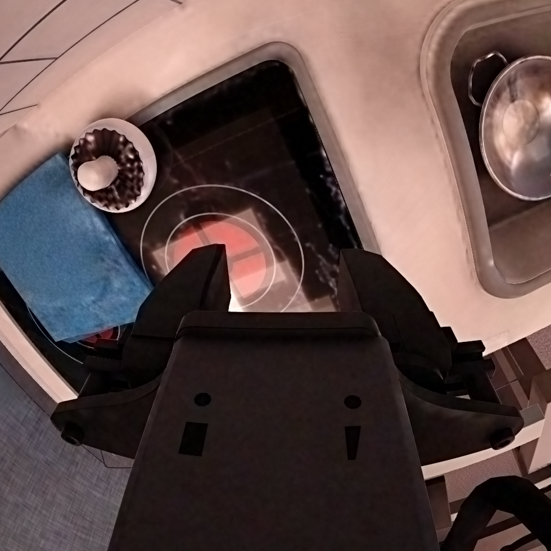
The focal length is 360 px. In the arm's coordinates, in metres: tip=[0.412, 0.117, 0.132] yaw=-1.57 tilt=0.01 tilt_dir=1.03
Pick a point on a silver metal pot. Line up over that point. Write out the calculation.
Silver metal pot: pixel (545, 116)
Spot straight below the gripper: (289, 204)
Offset right in the picture ~ 0.184 m
Offset up in the picture ~ 0.048 m
Picture right, in the arm's axes = (cos(yaw), sin(yaw)) = (cos(-1.57), sin(-1.57)) = (0.001, -1.000)
Picture up, in the arm's axes = (-sin(yaw), cos(yaw)) = (1.000, 0.001)
Move = offset right * picture right + offset up * picture up = 0.184 * (0.001, -1.000) + 0.048 * (1.000, 0.001) = (0.048, -0.184) m
New position = tip + move = (0.412, 0.117) + (0.048, -0.184) = (0.460, -0.067) m
Length of the move = sqrt(0.048**2 + (-0.184)**2) = 0.190 m
Lined up before the move (within 0.02 m)? 0.190 >= 0.02, so no
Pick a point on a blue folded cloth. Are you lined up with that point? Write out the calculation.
Blue folded cloth: pixel (75, 250)
Spot straight below the gripper: (289, 204)
Offset right in the picture ~ -0.125 m
Offset up in the picture ~ -0.024 m
Picture right, in the arm's axes = (cos(yaw), sin(yaw)) = (cos(-1.57), sin(-1.57)) = (0.001, -1.000)
Picture up, in the arm's axes = (-sin(yaw), cos(yaw)) = (1.000, 0.001)
Move = offset right * picture right + offset up * picture up = -0.125 * (0.001, -1.000) + (-0.024) * (1.000, 0.001) = (-0.024, 0.125) m
New position = tip + move = (0.412, 0.117) + (-0.024, 0.125) = (0.388, 0.242) m
Length of the move = sqrt((-0.024)**2 + 0.125**2) = 0.127 m
Lined up (within 0.02 m)? 0.127 >= 0.02, so no
